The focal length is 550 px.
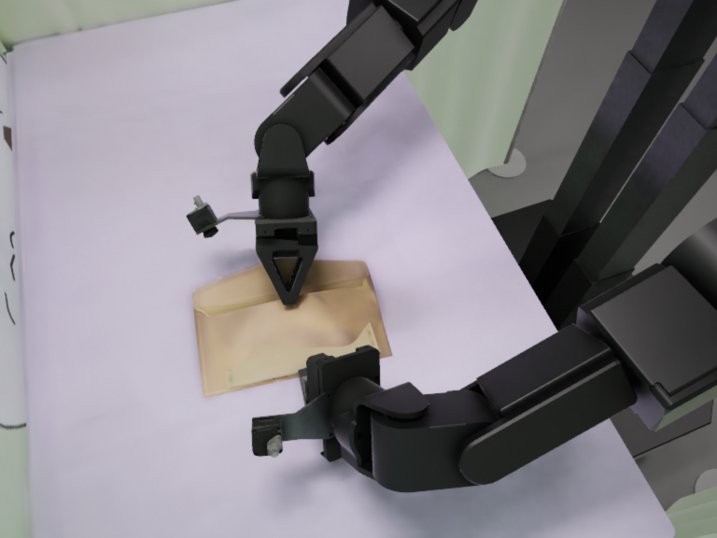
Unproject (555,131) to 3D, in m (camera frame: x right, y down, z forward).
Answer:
(0.666, -0.466, 1.853)

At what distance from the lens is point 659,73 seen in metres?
0.623

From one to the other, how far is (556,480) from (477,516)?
0.303ft

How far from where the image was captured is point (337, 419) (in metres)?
0.485

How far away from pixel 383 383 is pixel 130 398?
0.916 feet

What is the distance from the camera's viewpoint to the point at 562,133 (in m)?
1.849

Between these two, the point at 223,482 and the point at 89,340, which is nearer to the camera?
the point at 223,482

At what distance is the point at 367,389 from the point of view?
1.625ft

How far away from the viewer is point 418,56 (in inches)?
25.39

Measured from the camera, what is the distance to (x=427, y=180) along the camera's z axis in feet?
2.522

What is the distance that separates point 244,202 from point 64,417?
0.336 meters

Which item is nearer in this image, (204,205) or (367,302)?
(204,205)

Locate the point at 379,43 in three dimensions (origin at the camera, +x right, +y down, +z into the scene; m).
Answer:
(0.023, -0.248, 0.602)

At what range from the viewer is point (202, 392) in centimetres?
60.6

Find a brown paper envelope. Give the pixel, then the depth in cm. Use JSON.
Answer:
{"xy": [219, 310], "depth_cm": 65.2}

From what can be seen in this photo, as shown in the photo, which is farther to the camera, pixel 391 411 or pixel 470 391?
pixel 470 391

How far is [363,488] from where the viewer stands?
1.824ft

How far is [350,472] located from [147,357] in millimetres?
265
